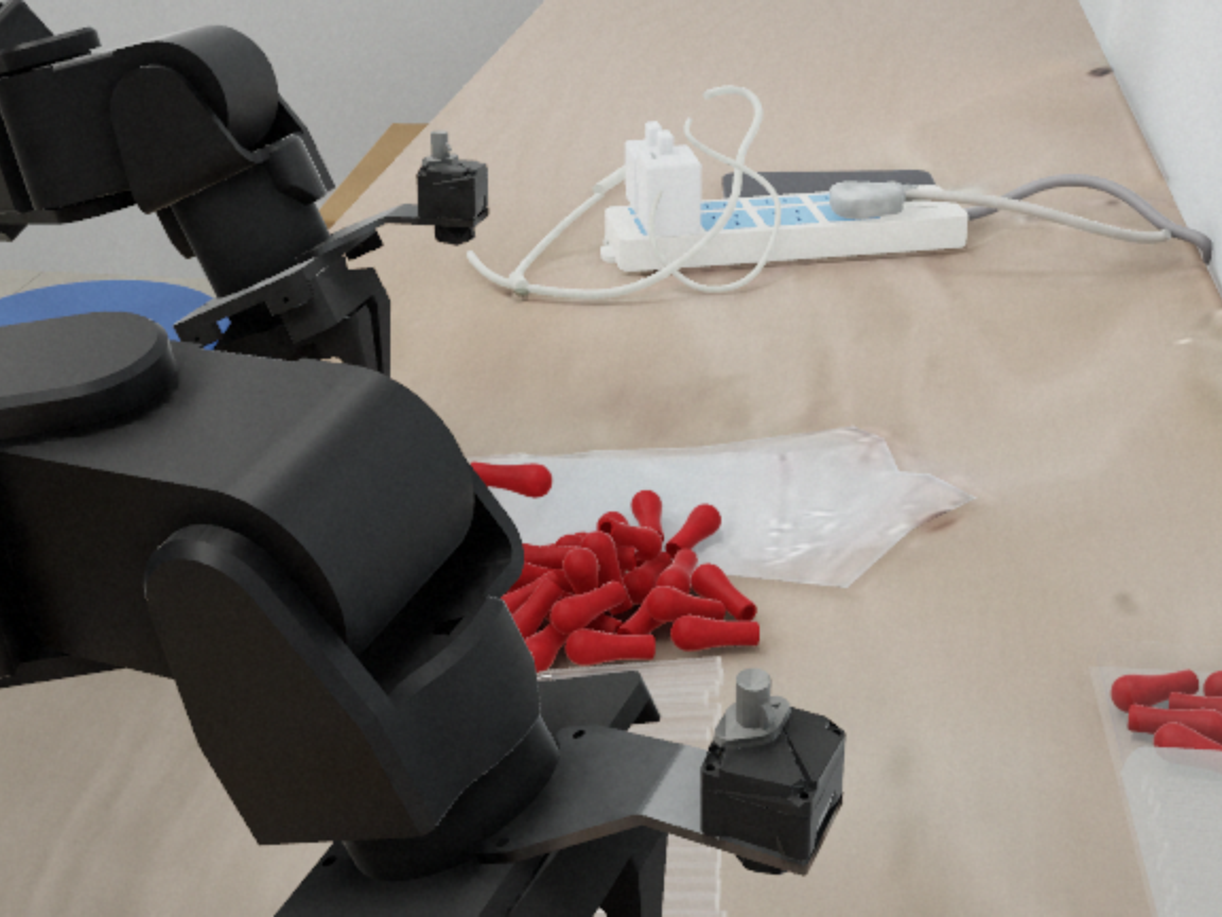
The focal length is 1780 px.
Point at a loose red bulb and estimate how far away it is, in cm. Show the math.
Pixel: (624, 648)
Edges: (564, 647), (655, 647)
Size in the image = 655 - 564 = 91 px
Actual size ≈ 3.8 cm
Depth = focal length × actual size / size in the image = 1780 × 3.8 / 91 = 74.3 cm
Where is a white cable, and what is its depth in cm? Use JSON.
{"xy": [648, 283], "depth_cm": 112.4}
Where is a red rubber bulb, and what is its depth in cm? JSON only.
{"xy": [620, 531], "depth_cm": 79.2}
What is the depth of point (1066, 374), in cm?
101.4
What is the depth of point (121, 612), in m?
0.412
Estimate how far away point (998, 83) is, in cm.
158.0
